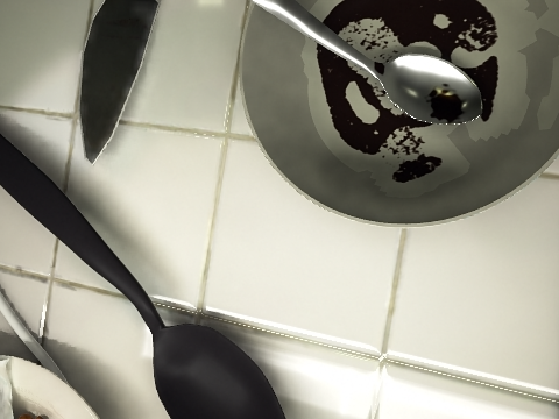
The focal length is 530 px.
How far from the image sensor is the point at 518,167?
0.753 ft

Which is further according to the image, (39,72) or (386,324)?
(39,72)

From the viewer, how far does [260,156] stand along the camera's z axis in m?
0.312

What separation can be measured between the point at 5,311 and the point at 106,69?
0.578 feet

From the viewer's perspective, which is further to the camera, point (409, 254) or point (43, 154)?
point (43, 154)

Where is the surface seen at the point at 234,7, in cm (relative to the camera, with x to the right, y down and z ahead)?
(-2.7, -12.1, 31.8)

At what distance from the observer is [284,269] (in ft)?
1.007

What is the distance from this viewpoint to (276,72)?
0.271 metres

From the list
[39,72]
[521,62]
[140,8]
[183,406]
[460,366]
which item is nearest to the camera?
[521,62]

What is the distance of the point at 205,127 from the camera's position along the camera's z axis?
0.322 meters

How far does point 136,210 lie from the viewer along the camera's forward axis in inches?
13.14

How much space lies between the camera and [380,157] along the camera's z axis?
0.282 metres

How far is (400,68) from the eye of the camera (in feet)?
0.891

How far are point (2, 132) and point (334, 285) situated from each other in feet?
0.828

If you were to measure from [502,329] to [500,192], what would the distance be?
0.091 m

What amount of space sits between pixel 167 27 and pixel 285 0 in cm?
11.3

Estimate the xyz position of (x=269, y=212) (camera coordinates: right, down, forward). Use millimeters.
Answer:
(-6, 2, 310)
